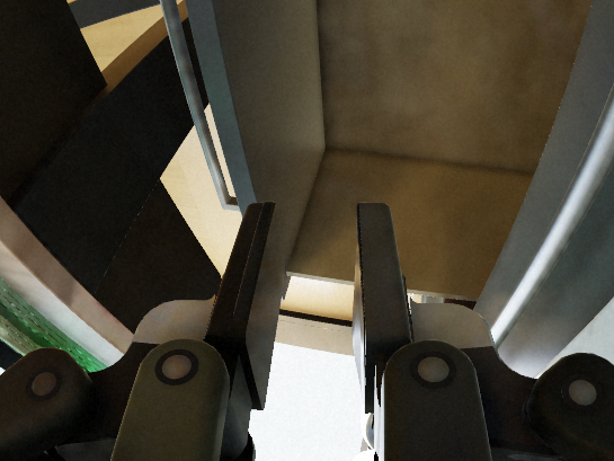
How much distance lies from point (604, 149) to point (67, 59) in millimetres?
350

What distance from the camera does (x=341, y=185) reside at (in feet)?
2.16

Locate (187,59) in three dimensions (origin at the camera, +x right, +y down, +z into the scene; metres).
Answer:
(-0.103, -0.142, 0.325)

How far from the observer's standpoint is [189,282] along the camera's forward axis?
46.5 centimetres

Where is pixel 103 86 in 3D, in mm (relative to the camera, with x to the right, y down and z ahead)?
(-177, -119, 318)

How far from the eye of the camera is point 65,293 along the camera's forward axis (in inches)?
10.27

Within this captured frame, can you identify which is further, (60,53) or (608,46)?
(60,53)

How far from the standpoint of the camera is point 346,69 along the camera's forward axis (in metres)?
0.58

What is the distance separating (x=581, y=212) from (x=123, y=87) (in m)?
0.34

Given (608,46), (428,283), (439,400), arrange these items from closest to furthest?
(439,400)
(608,46)
(428,283)

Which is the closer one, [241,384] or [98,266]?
[241,384]

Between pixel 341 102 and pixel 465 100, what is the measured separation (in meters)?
0.19

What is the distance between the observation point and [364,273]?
2.60 inches

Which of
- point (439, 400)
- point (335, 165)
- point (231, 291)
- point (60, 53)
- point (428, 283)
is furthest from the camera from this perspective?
point (335, 165)

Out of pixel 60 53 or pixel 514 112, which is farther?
pixel 514 112

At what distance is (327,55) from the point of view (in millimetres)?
571

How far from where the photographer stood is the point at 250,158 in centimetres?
38.4

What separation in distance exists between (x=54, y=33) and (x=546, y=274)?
365mm

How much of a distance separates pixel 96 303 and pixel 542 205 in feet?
1.10

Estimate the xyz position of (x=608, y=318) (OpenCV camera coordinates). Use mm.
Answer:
(113, 36, 128)

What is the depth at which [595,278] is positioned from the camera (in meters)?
0.17

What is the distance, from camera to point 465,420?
0.04 meters

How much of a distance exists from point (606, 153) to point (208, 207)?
1.60 m
